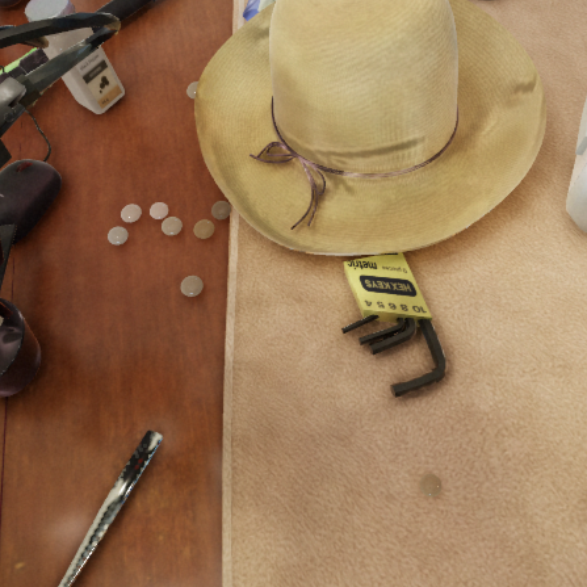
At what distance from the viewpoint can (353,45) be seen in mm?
375

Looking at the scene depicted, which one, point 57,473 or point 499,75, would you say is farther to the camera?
point 499,75

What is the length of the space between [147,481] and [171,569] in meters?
0.066

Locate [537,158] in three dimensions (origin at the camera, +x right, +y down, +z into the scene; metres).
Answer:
(0.228, -0.125, 0.479)

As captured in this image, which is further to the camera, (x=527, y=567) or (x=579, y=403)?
(x=579, y=403)

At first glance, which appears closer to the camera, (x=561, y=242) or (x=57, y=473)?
(x=57, y=473)

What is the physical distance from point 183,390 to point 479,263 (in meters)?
0.273

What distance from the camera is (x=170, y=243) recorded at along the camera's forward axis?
48.7 cm

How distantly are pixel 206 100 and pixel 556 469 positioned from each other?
17.98 inches

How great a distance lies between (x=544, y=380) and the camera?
0.383 m

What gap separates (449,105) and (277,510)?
35.3 centimetres

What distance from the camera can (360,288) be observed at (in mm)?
416

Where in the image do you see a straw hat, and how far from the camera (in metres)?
(309, 86), 0.404 metres

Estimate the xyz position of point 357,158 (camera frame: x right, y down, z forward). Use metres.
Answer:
(0.056, -0.115, 0.445)

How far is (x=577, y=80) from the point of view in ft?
1.696

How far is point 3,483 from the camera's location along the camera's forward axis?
0.399 meters

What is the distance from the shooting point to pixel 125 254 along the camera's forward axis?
488 mm

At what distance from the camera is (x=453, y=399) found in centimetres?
38.4
